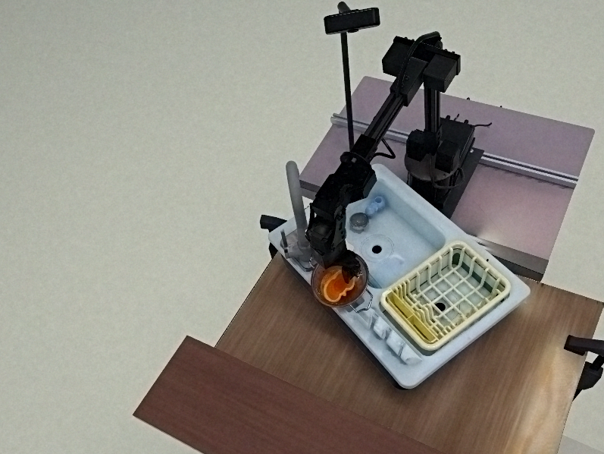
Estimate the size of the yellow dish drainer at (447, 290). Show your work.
Actual size ≈ 18.8 cm
Endpoints: (401, 327), (487, 261)
Size in the image = √((487 − 401)² + (327 − 261)²) = 108 px
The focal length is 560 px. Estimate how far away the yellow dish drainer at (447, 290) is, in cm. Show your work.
Distance from the camera = focal length × actual size / size in the image = 560 × 18.8 / 108 = 97.5 cm
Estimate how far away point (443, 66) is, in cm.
80.0
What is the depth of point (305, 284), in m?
1.02
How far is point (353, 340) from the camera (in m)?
0.97
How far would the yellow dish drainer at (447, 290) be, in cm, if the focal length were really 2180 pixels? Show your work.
Distance from the camera = focal length × actual size / size in the image = 2180 × 18.8 / 108 = 379.5 cm
